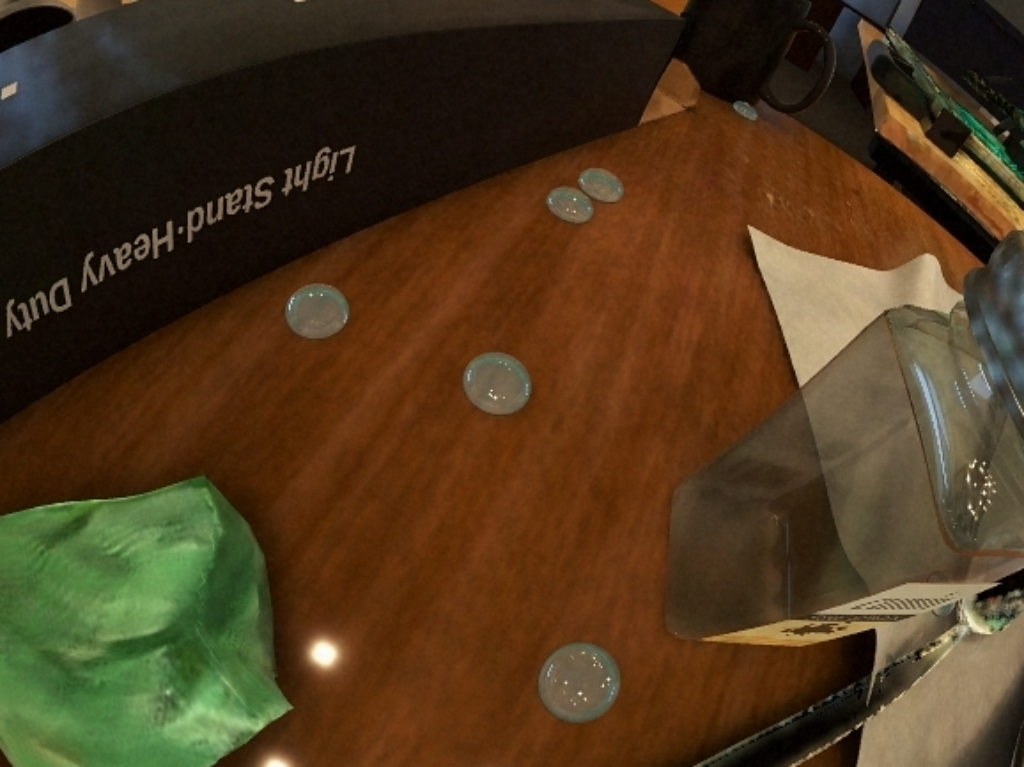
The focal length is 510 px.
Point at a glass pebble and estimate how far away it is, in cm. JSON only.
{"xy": [502, 372], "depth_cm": 13.2}
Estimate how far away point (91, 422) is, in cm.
10.4
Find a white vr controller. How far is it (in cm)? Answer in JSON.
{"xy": [16, 2], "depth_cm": 14.0}
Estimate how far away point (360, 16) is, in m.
0.116
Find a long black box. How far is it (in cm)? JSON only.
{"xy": [433, 87], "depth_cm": 13.4}
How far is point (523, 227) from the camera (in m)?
0.181
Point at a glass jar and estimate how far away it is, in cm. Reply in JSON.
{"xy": [920, 443], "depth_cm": 5.2}
